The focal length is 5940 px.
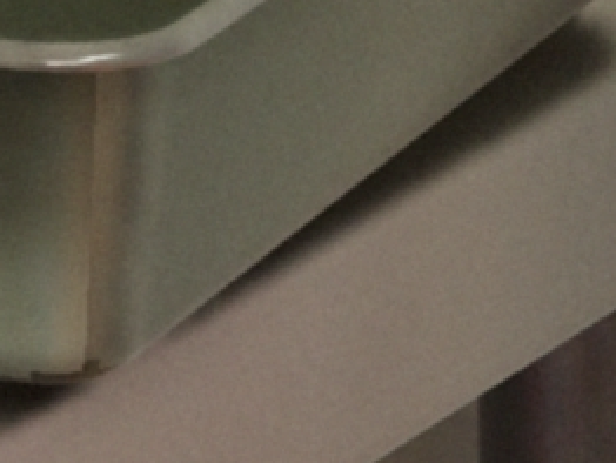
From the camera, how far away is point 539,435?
3.614 ft

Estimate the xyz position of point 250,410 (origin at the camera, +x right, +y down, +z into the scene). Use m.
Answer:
(-0.008, 0.026, 0.854)

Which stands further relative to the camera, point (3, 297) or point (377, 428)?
point (377, 428)

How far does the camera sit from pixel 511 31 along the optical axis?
0.933m

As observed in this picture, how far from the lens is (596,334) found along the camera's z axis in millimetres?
1094

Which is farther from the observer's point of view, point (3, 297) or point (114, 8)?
point (114, 8)

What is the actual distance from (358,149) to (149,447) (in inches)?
2.65

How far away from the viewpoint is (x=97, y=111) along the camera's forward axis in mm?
777

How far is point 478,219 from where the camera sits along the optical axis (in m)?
0.911

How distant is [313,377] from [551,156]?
0.079 meters

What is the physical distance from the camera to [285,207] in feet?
2.778

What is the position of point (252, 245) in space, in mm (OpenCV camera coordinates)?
(-8, 2, 837)

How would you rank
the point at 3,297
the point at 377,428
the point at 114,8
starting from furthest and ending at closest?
the point at 114,8
the point at 377,428
the point at 3,297

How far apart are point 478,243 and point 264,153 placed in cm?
8.8

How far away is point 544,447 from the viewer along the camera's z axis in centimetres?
110.2

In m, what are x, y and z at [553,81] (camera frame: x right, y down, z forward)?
(0.039, -0.024, 0.948)

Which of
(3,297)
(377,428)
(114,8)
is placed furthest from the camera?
(114,8)

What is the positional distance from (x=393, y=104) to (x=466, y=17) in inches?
1.19

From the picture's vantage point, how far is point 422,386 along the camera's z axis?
0.902 meters

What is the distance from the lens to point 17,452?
79.7cm

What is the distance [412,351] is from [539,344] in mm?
44
